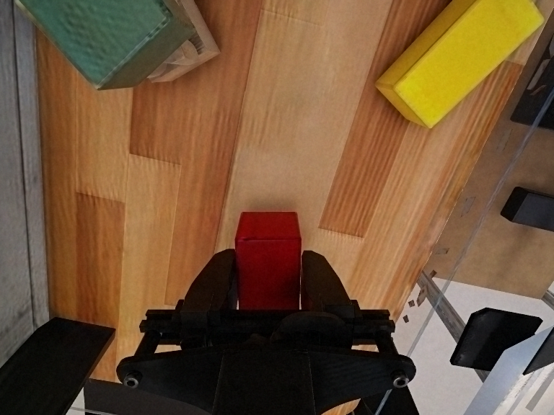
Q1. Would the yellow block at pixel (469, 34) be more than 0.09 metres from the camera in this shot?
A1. yes

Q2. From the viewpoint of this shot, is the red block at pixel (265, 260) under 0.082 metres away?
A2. no

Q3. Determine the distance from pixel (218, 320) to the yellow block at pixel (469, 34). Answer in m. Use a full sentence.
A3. Going straight from pixel (218, 320) to the yellow block at pixel (469, 34) covers 0.154 metres.

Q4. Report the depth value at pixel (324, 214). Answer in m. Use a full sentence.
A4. In this image, the depth of pixel (324, 214) is roughly 0.198 metres.

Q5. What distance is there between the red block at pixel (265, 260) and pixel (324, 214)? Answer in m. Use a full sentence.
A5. Measured in 3D, the distance from the red block at pixel (265, 260) to pixel (324, 214) is 0.067 metres.

